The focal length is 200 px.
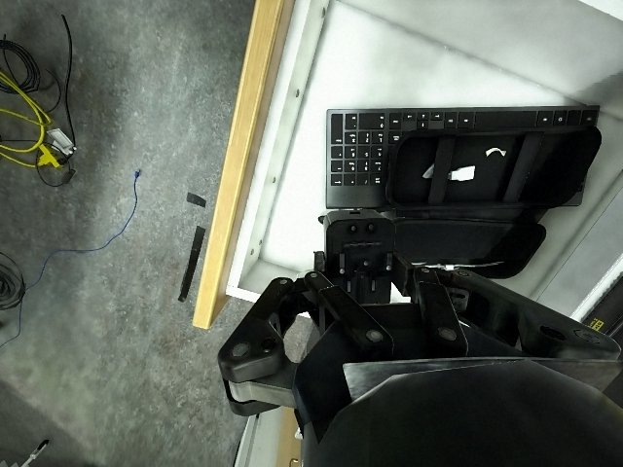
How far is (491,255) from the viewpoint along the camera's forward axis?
29.3 cm

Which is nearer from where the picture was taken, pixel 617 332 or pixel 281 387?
pixel 281 387

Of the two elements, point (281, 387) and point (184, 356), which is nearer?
point (281, 387)

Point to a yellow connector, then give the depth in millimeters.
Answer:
[52,158], 943 millimeters

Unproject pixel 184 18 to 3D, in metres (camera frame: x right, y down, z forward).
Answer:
(-0.527, -0.890, 0.810)

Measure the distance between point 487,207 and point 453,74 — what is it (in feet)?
0.598

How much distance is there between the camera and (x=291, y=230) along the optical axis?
318 mm

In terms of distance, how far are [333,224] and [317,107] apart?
0.217 meters

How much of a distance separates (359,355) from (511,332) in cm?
8.6

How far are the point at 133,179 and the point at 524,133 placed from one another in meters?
1.388

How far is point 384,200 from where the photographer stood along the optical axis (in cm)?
28.1

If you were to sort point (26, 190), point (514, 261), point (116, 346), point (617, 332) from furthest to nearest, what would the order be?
1. point (116, 346)
2. point (26, 190)
3. point (514, 261)
4. point (617, 332)

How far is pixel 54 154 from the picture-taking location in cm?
95.5

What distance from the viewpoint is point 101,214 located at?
103.9 centimetres

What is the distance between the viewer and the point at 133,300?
118.0 cm

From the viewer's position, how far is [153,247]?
108.7 cm

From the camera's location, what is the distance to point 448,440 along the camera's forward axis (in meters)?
0.029

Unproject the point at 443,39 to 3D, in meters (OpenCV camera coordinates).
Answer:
(0.164, -0.241, 0.243)

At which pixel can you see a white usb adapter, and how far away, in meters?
(459, 175), 0.260 meters
